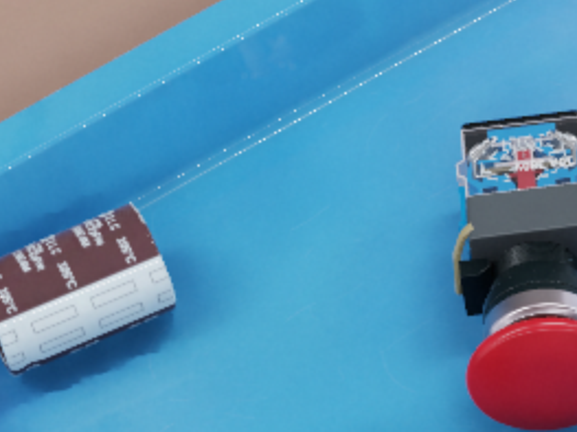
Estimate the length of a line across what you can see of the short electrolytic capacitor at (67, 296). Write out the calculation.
True size ~ 2.9 cm
Endpoints: (43, 239), (88, 346)
Size in the image = sqrt((88 - 43)**2 + (346 - 239)**2) = 116 px
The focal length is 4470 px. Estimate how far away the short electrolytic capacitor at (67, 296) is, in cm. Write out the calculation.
Distance from the camera = focal length * true size / size in the image = 4470 * 2.9 / 116 = 111.8 cm
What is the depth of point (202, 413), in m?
1.12
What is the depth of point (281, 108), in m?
1.18
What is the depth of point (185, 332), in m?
1.14
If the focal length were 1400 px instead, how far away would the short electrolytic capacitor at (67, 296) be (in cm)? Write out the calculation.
Distance from the camera = focal length * true size / size in the image = 1400 * 2.9 / 116 = 35.0 cm
